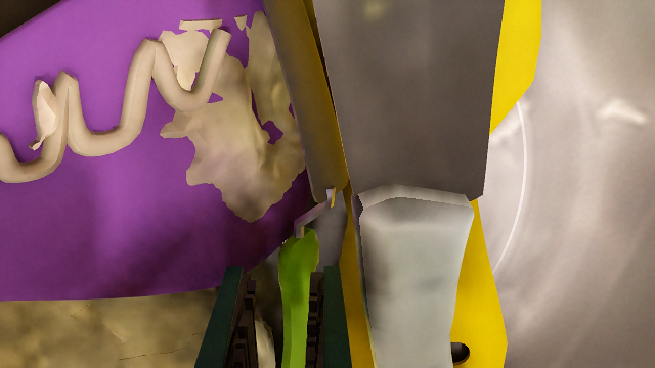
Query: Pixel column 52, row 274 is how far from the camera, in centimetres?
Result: ~12.1 centimetres.
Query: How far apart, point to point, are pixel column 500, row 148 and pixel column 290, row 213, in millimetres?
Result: ~73 millimetres.
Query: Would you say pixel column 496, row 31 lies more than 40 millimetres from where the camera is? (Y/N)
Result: Y.
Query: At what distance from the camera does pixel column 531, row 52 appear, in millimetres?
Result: ~170 millimetres.
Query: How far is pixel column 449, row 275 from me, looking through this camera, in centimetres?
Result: ~14.0 centimetres.
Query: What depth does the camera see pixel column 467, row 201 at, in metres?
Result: ~0.133 metres.
